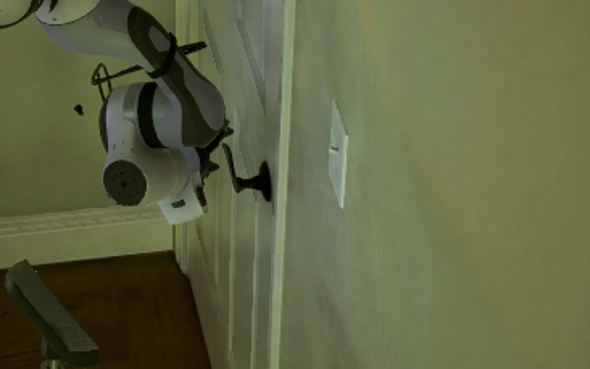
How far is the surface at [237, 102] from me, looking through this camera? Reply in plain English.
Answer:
376 centimetres.
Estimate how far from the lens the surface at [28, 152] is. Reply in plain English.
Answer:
The camera is 449 centimetres from the surface at [28, 152].
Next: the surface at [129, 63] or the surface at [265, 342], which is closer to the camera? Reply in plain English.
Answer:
Looks like the surface at [265, 342].
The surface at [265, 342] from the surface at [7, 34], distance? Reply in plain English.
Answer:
Straight line: 92 centimetres.
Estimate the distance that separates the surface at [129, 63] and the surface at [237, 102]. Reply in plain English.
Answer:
The distance is about 68 centimetres.
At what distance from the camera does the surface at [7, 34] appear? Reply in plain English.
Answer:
Maybe 429 centimetres.
